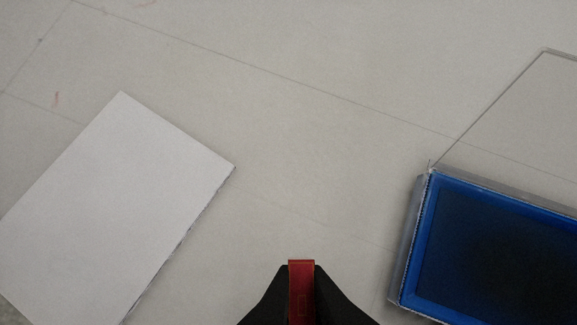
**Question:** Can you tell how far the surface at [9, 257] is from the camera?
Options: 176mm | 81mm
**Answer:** 176mm

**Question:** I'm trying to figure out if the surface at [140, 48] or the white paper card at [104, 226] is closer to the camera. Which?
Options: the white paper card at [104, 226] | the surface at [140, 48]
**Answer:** the white paper card at [104, 226]

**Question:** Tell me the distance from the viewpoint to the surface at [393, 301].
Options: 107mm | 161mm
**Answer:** 161mm

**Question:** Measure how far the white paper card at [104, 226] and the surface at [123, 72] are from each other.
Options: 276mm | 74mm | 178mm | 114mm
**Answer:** 114mm

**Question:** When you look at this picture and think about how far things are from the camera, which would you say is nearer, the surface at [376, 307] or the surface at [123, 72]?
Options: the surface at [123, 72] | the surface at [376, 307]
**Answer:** the surface at [376, 307]

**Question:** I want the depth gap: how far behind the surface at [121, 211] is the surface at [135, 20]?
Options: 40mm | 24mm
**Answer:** 40mm

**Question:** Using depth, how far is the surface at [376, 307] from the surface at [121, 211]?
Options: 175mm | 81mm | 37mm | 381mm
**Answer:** 175mm

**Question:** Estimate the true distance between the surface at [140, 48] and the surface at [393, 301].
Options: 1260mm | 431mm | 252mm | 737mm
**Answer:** 252mm

